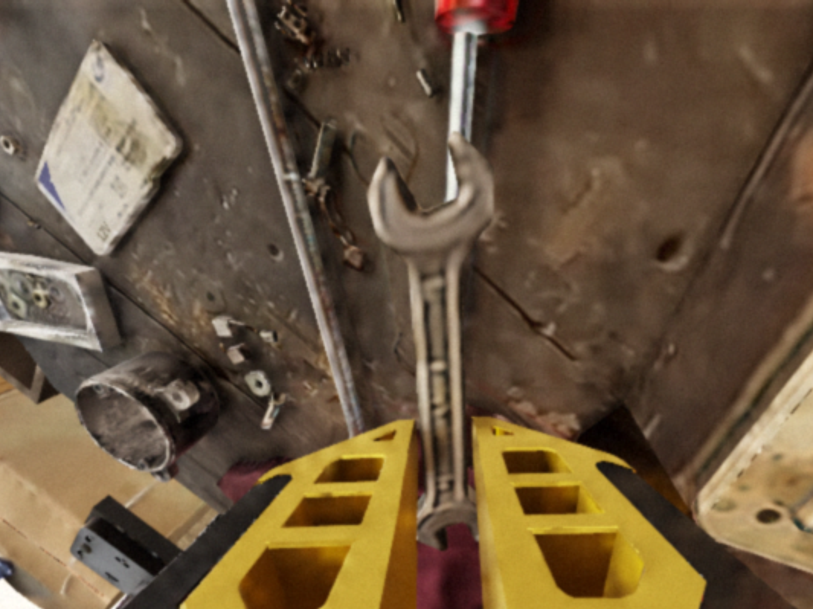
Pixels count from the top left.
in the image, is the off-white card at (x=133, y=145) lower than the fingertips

no

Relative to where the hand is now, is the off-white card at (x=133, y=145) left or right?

left

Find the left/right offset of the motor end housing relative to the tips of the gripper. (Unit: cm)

18.4 left

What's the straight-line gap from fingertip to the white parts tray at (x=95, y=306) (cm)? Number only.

21.5

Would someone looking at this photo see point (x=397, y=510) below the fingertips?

yes

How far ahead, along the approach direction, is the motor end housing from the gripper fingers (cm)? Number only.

8.9

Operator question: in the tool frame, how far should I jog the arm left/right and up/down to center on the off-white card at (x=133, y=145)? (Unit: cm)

13.4 left, 7.3 up

